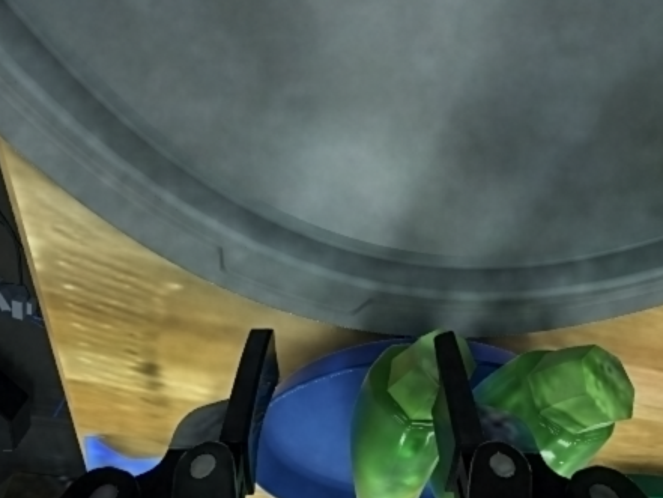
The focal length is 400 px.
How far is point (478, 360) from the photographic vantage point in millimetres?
156

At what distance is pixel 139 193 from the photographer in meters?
0.129

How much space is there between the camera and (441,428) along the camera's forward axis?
0.105 m

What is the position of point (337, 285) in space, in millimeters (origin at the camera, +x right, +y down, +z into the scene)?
(2, 14, 149)

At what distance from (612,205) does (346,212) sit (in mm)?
90

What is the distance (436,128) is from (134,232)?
10.3cm

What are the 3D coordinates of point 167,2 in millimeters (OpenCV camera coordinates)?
(-41, -62, 102)

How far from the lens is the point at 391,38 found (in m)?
0.104

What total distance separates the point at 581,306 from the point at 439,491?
0.118 m

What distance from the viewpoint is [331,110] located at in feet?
0.383

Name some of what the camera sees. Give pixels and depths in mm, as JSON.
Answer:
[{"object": "zucchini", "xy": [387, 416], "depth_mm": 128}]

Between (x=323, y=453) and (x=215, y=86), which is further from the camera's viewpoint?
(x=323, y=453)

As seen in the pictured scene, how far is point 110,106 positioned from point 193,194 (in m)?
0.033

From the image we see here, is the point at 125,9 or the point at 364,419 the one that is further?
the point at 364,419

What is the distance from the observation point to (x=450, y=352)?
111mm

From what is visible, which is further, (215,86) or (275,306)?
(275,306)

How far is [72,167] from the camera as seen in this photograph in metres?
0.123

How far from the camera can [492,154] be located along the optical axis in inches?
4.81
